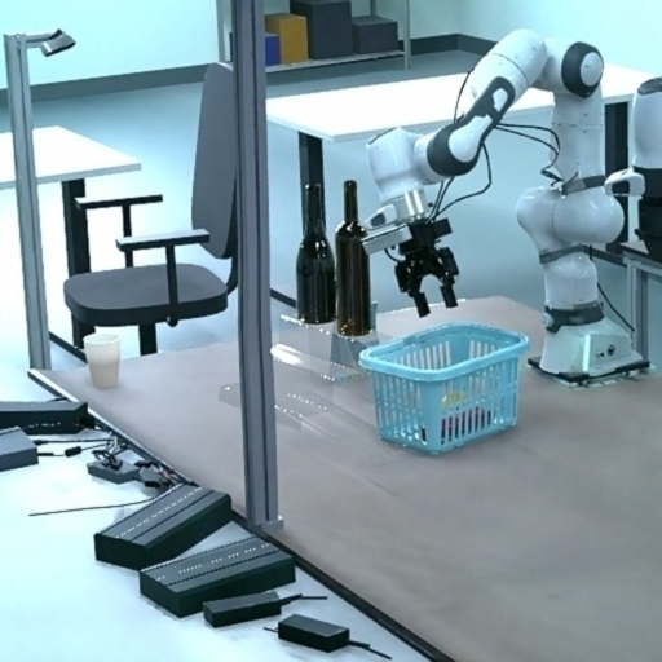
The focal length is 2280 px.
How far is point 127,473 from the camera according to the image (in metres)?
4.364

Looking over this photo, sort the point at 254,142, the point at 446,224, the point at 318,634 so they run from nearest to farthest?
the point at 318,634 < the point at 254,142 < the point at 446,224

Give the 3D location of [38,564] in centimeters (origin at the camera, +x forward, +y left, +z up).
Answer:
(398.2, 51.0, -40.7)

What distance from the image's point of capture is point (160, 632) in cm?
367.2

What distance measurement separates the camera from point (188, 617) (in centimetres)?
372.9

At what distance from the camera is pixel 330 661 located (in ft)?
11.613

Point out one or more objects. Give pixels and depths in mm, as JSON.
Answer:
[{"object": "small computer", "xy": [26, 455], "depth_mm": 4477}, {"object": "light blue plastic basket", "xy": [468, 332], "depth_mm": 4691}, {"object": "small adapter", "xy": [314, 634], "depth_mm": 3574}, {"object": "dark wine bottle", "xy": [323, 295], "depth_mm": 4820}]

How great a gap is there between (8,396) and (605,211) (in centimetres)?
134.0

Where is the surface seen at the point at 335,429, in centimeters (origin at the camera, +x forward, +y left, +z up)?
(463.3, -0.9, -20.1)

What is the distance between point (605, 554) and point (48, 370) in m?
1.661

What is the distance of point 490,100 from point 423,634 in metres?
1.300

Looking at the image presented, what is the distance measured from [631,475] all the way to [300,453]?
2.158 ft

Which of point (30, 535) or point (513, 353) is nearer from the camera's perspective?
point (30, 535)

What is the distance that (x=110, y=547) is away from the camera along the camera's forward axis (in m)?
3.957

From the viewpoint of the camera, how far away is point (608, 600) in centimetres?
373.1

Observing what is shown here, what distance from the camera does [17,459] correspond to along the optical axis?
4470 millimetres

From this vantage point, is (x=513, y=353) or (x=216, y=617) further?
(x=513, y=353)

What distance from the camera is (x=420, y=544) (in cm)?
400.3
